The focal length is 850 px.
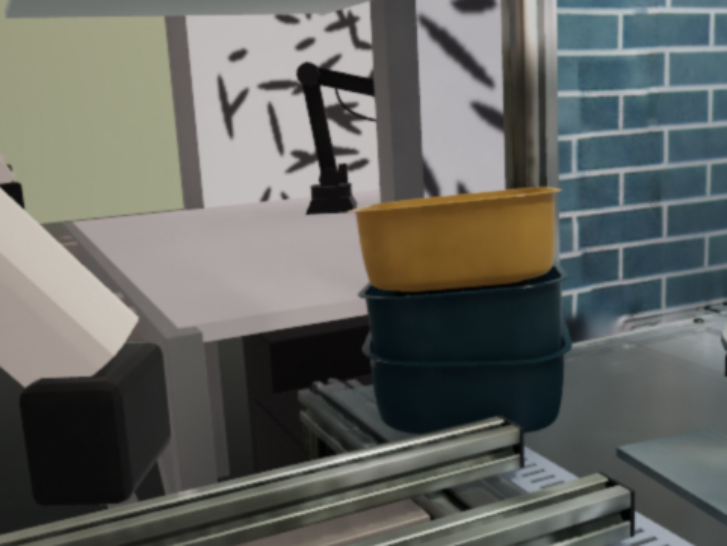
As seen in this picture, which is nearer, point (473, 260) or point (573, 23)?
point (473, 260)

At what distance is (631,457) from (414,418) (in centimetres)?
15.8

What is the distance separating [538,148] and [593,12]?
148mm

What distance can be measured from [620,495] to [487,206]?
22.2 cm

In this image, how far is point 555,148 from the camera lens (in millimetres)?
847

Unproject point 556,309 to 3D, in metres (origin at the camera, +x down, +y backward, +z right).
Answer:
(0.027, -0.636, 0.145)

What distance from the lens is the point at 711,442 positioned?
0.603 meters

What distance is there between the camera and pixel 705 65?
3.039 ft

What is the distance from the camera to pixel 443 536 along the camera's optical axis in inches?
18.29

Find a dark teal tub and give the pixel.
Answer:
(420, 319)

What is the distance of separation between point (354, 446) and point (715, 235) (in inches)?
21.06

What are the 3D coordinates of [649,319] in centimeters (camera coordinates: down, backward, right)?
(5.3, -95.4, 32.1)

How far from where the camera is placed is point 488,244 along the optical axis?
0.613m

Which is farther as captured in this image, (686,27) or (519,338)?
(686,27)

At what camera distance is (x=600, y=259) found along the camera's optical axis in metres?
0.911

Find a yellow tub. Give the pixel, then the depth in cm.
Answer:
(452, 232), 61.4 cm

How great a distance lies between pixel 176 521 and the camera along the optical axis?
1.624 feet

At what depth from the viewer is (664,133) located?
919mm

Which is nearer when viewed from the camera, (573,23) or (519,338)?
(519,338)
